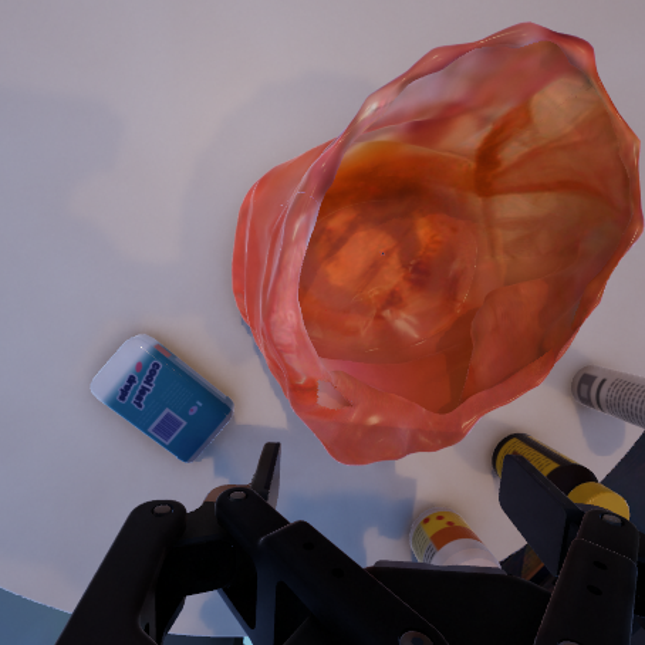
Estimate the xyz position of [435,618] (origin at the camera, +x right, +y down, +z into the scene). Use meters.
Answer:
(0.021, 0.057, 0.073)

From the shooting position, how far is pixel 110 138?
0.302 meters

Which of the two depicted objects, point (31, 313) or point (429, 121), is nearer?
point (429, 121)

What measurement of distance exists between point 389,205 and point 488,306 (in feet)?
0.423

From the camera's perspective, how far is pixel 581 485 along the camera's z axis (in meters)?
0.291

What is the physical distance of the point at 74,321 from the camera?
1.020 ft

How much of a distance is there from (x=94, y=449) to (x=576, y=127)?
0.418 meters

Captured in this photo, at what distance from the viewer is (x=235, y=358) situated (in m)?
0.333

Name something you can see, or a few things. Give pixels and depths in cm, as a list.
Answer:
- orange plastic bag (493, 165): 28.8 cm
- tall white cylindrical bottle (608, 385): 34.3 cm
- blue box (162, 377): 29.3 cm

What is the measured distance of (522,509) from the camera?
0.439ft

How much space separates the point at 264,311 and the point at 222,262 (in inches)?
5.47

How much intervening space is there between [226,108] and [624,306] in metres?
0.408

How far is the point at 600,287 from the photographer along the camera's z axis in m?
0.196

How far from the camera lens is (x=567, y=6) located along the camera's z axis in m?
0.344

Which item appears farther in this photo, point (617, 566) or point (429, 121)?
point (429, 121)

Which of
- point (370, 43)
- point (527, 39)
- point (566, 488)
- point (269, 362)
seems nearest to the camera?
point (527, 39)

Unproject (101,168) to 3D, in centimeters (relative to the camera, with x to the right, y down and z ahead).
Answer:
(-17.6, -12.2, 30.3)

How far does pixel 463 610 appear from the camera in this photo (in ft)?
0.247
